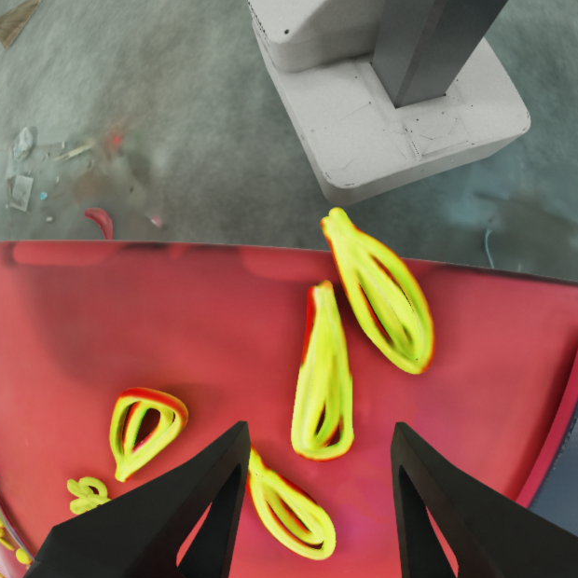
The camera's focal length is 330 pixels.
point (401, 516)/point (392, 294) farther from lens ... Point (392, 294)
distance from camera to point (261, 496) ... 5.3 inches
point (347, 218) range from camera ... 4.7 inches
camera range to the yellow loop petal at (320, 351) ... 4.9 inches
